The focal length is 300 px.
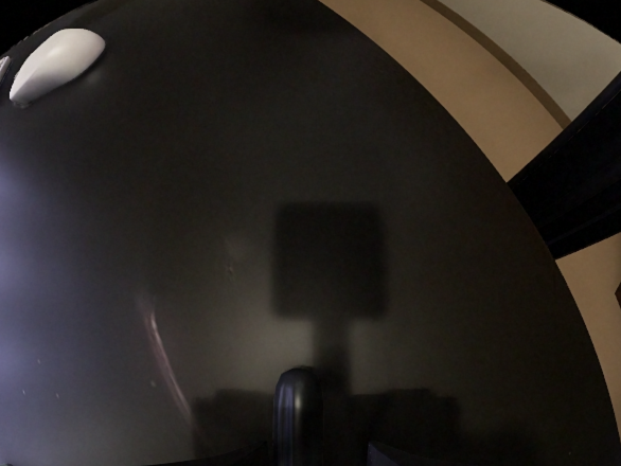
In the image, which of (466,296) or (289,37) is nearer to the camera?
(466,296)

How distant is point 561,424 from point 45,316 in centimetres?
26.9

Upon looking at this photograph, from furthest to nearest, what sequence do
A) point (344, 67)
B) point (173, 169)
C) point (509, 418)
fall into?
point (344, 67) > point (173, 169) > point (509, 418)

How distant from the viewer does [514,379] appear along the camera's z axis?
96 mm

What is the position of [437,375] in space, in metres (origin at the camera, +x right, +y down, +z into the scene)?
(0.050, 0.056, 0.099)

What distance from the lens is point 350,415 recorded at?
0.095m

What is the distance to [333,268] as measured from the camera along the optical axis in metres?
0.114

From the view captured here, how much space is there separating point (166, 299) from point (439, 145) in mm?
145

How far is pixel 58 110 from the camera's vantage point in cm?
15.3

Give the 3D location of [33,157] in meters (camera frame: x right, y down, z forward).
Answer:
(-0.197, -0.057, 0.140)

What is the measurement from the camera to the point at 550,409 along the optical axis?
0.293 feet

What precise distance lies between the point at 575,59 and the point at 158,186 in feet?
5.856

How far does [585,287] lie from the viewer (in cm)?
85.8

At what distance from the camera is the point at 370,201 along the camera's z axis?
124mm

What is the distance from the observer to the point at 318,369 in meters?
0.101

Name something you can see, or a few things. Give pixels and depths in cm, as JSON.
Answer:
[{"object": "white computer mouse", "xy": [76, 55], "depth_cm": 15.3}, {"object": "black handled screwdriver", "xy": [303, 448], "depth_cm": 7.6}]

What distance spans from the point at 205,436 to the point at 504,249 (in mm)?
153

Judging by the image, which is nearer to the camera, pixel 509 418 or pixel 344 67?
pixel 509 418
